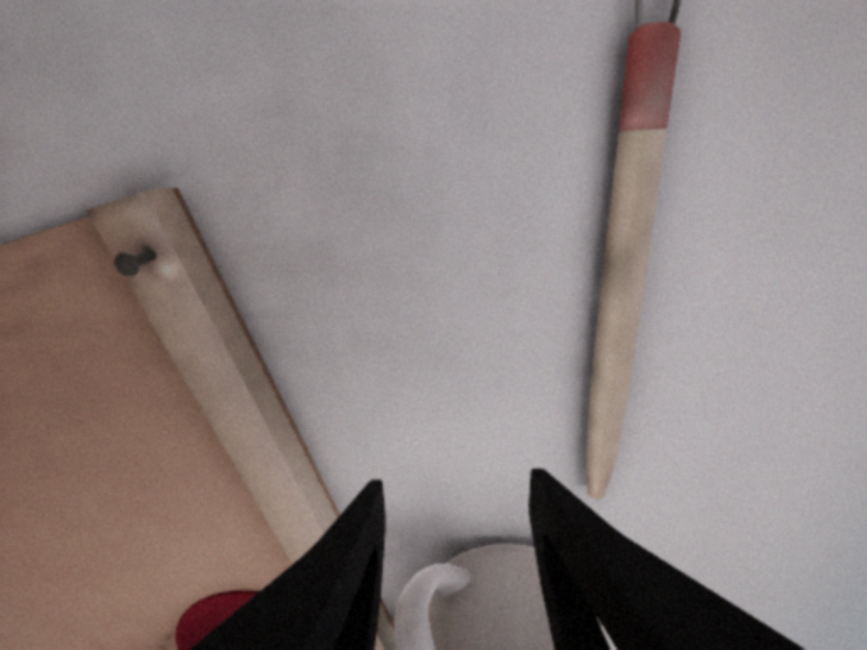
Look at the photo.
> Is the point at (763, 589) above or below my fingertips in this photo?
The point at (763, 589) appears below the fingertips in the photo.
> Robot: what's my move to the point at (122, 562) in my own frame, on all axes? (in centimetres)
Should be 16.2cm left, 11.2cm down and 7.1cm forward.
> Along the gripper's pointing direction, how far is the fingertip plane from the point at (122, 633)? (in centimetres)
Still 7.2cm.
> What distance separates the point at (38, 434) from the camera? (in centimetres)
Roughly 18.9cm from the viewpoint.
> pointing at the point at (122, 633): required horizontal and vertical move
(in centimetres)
17.7cm left and 16.7cm down, then it's aligned.
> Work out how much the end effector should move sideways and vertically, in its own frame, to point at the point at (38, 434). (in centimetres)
You'd move 17.7cm left and 3.4cm down.
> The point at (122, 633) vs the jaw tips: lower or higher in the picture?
In the picture, the point at (122, 633) appears lower than the jaw tips.
